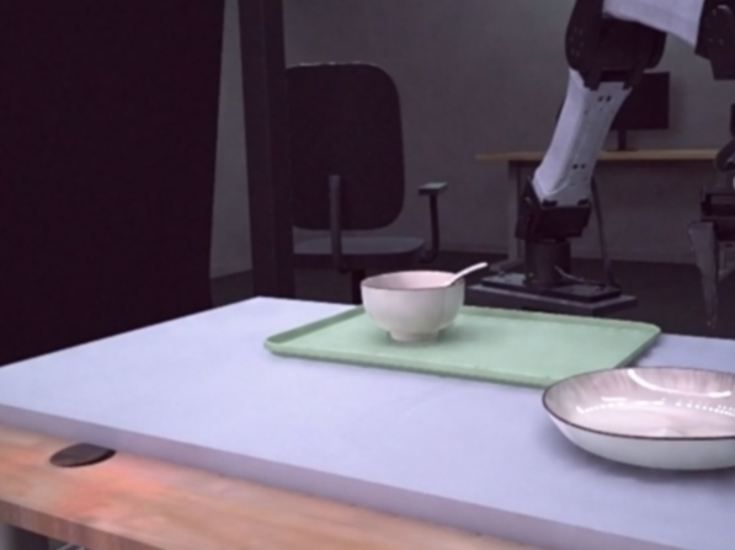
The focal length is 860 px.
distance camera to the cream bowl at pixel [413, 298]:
91 centimeters
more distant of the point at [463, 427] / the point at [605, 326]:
the point at [605, 326]
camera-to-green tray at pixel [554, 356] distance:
87 centimeters
